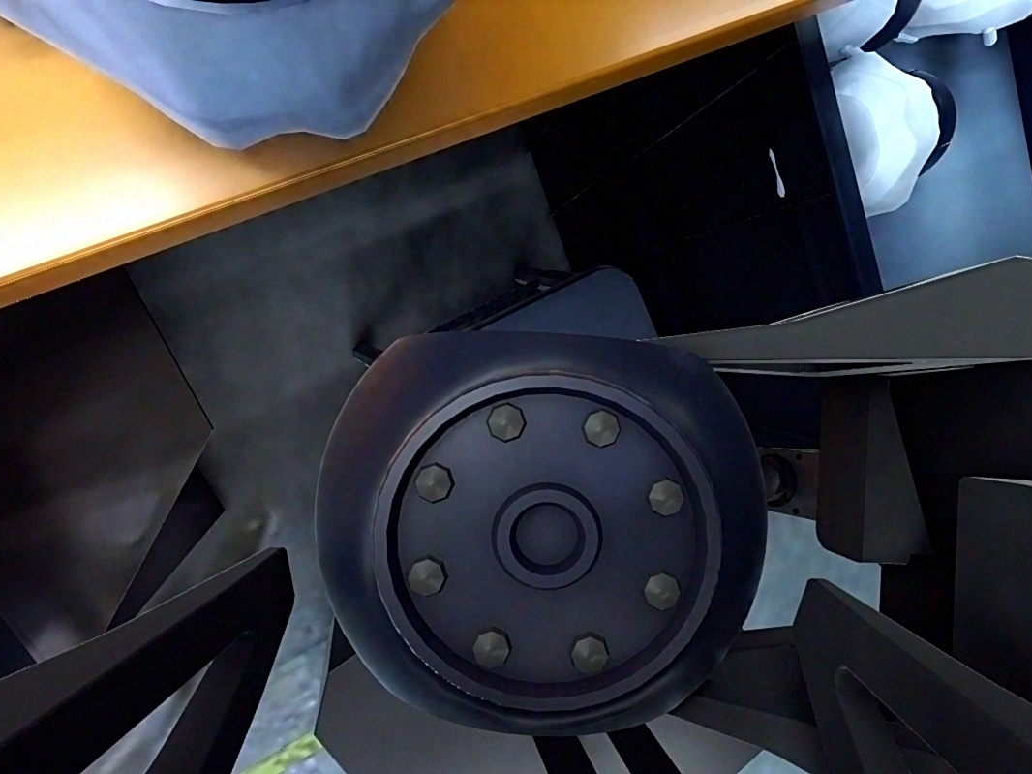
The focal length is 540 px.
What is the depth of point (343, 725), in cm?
74.3
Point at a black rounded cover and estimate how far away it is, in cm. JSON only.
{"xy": [460, 584], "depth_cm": 9.1}
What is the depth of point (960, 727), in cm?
6.6
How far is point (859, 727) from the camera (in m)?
0.087
